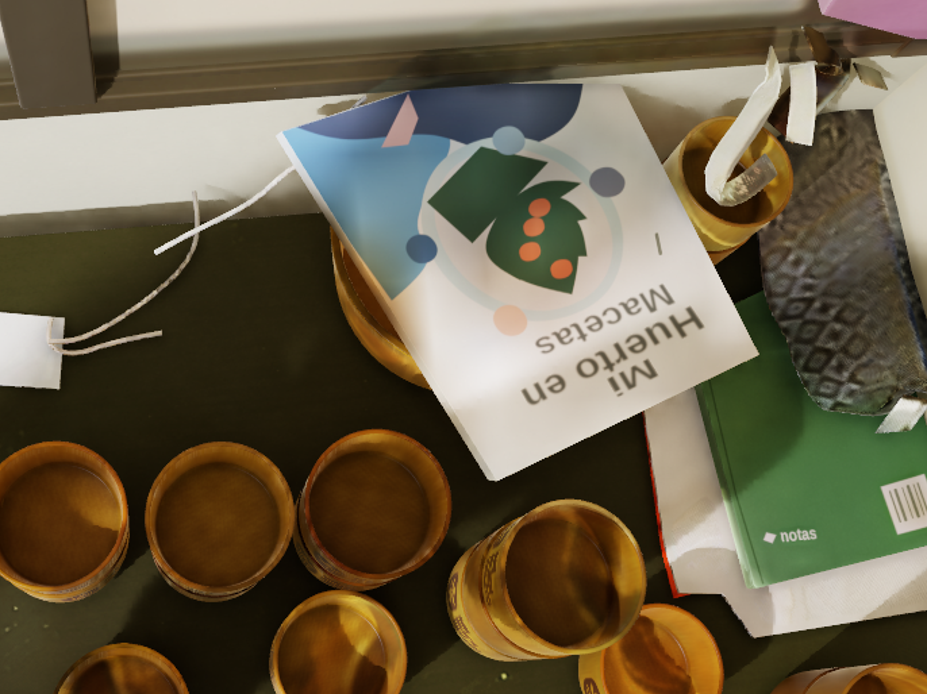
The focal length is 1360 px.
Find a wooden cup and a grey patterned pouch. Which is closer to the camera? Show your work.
Wooden cup: pixel (324, 685), depth ≈ 87.9 cm
Grey patterned pouch: pixel (847, 305), depth ≈ 99.1 cm
Depths: 87.9 < 99.1
Closer: wooden cup
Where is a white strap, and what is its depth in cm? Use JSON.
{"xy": [810, 77], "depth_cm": 86.1}
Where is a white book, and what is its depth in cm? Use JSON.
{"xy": [523, 313], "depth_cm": 88.5}
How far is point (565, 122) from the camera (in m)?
0.913
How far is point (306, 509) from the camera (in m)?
0.810
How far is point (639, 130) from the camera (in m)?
0.930
